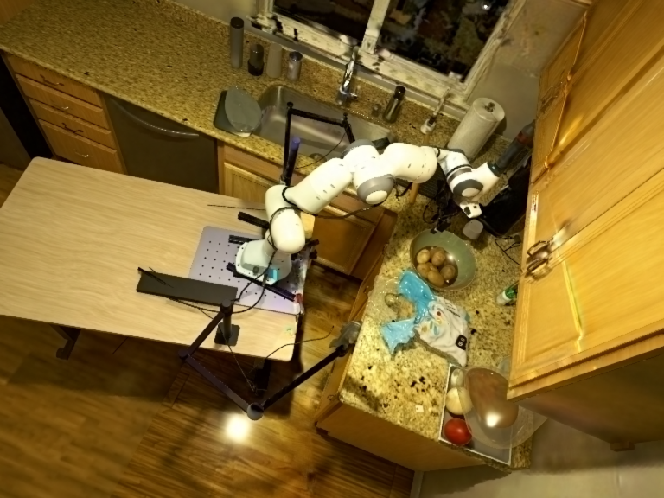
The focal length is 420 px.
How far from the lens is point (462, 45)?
1986 millimetres

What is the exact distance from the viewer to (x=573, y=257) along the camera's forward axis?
3.422 feet

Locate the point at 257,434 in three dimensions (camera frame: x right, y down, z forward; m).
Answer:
(-0.391, 0.970, 2.196)

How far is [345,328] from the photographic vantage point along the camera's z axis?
6.054ft

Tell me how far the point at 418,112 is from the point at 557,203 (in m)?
1.18

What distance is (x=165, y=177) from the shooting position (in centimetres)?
243.8

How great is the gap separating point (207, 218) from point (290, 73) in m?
0.94

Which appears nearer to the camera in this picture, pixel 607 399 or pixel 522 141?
pixel 607 399

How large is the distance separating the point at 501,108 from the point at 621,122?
1.00 m

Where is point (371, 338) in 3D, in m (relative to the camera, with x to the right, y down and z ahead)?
(0.151, 0.344, 1.613)

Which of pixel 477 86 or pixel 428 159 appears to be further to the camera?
pixel 477 86

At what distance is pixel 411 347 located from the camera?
1.63m

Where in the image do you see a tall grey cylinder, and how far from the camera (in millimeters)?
(239, 40), 2070 millimeters

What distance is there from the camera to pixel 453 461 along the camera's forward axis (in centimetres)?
179.4

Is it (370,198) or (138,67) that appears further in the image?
(138,67)

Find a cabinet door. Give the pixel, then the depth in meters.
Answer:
(609, 275), 0.884 meters

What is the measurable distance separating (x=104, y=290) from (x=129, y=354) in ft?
2.78

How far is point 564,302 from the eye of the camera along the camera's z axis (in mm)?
1006

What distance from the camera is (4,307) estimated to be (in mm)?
1466
